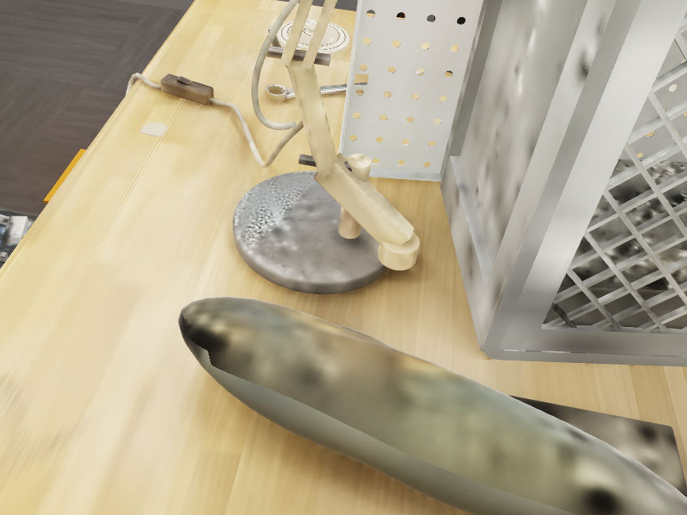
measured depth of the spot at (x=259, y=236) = 0.597 m
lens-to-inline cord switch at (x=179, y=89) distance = 0.757 m
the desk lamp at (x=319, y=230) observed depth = 0.610 m
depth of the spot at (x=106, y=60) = 2.247 m
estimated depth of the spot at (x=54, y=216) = 0.609 m
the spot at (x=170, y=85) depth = 0.759 m
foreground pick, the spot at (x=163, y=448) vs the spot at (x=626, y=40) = The spot at (x=626, y=40)
